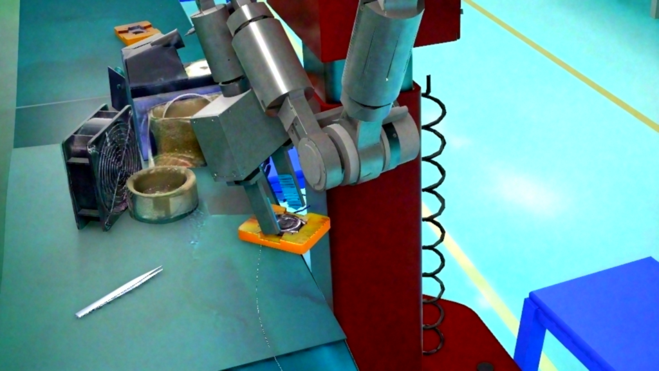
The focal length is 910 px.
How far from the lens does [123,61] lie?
1.343 meters

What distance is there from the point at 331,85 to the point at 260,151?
0.140 metres

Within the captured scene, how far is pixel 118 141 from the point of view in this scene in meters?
1.224

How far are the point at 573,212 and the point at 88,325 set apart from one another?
1.838 m

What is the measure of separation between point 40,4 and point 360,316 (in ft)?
4.070

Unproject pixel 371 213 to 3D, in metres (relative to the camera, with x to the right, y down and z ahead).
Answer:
(0.057, 0.038, 1.235)

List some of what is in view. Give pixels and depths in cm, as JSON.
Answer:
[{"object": "silver white tweezers", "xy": [107, 299], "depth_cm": 103.3}, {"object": "black fan", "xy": [118, 161], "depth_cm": 119.8}, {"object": "round brown bowl", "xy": [149, 203], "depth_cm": 117.3}, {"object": "black soldering iron stand", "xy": [159, 62], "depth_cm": 132.6}]

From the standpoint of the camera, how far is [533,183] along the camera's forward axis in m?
2.723

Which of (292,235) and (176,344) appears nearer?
(176,344)

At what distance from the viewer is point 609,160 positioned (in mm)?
2830

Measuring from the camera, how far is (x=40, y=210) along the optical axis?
1.235m

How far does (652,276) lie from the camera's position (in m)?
1.514

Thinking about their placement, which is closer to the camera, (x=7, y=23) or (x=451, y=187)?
(x=7, y=23)

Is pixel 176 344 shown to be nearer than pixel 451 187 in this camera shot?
Yes

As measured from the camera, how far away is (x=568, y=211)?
8.433 ft

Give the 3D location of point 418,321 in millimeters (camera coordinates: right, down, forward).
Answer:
(133, 202, 1348)

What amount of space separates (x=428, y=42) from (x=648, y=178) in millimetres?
1852

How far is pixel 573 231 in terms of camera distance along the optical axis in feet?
8.122
